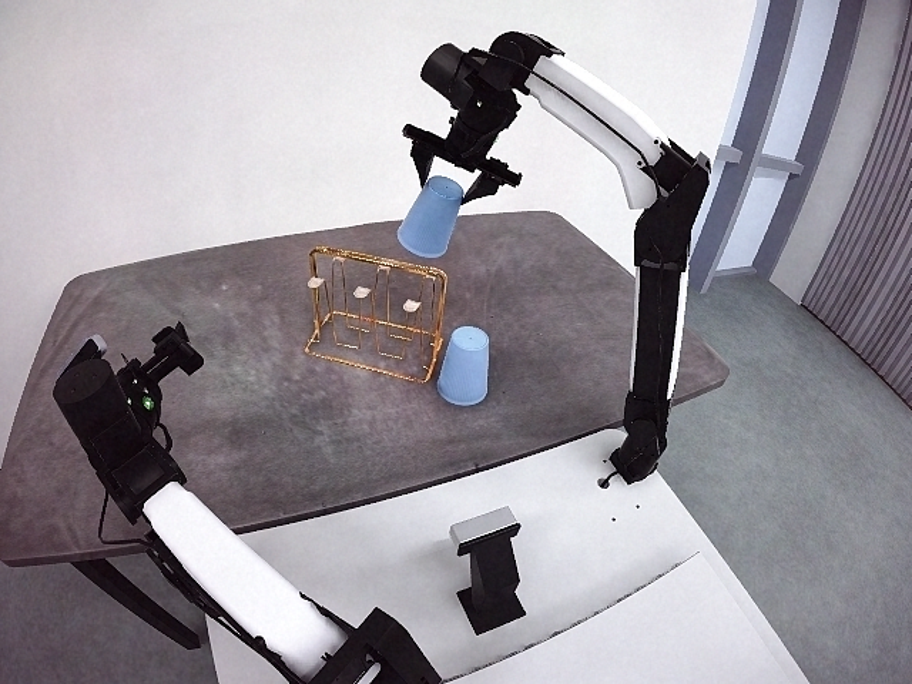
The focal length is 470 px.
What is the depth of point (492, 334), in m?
0.886
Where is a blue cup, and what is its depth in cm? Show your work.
Location: (456, 369)
Opposite edges: (461, 405), (465, 326)
Size in pixels = √((465 - 461)² + (405 - 326)²) = 79 px
Actual size ≈ 12.7 cm
Depth = focal length × actual size / size in pixels = 470 × 12.7 / 79 = 75.6 cm
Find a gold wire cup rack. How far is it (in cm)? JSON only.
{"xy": [366, 291], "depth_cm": 70.4}
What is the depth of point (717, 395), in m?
1.934
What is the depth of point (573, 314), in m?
0.968
